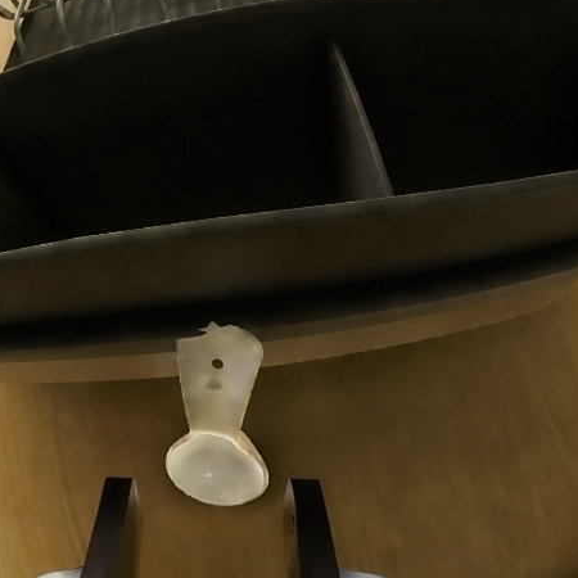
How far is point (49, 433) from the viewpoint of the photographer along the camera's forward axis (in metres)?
0.21

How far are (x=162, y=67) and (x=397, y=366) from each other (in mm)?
168

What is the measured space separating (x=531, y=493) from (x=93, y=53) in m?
0.25

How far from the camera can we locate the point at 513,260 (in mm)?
90

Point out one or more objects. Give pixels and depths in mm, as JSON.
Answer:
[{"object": "cutlery holder", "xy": [551, 132], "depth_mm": 129}, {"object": "white spoon", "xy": [206, 457], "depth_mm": 189}]

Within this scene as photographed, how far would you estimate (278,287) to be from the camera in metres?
0.09

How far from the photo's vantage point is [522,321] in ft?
0.69

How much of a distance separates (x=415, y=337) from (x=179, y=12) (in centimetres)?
24.7

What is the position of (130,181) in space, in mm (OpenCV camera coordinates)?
(-47, -31, 123)

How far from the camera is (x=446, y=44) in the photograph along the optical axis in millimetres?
92

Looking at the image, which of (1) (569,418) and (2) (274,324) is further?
(1) (569,418)

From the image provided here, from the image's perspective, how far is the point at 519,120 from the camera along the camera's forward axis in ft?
0.40

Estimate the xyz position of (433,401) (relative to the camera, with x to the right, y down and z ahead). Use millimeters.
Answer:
(69, 54, 203)

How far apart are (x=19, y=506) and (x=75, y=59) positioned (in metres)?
0.23

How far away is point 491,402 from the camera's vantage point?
200 mm

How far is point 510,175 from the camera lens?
149 millimetres

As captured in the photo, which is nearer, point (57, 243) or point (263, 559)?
point (57, 243)

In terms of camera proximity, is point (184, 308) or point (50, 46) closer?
point (184, 308)
